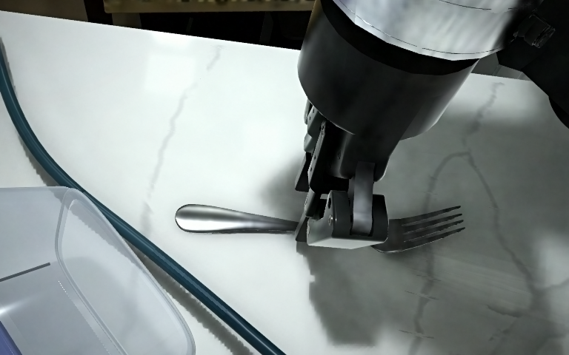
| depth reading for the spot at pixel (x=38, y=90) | 0.404m |
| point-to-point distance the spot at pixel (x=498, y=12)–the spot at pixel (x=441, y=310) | 0.230m |
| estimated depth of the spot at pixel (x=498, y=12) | 0.183m |
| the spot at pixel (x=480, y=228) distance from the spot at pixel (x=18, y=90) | 0.350m |
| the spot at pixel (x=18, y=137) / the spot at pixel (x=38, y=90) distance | 0.045m |
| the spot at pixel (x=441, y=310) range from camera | 0.362m |
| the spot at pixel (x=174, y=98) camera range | 0.424m |
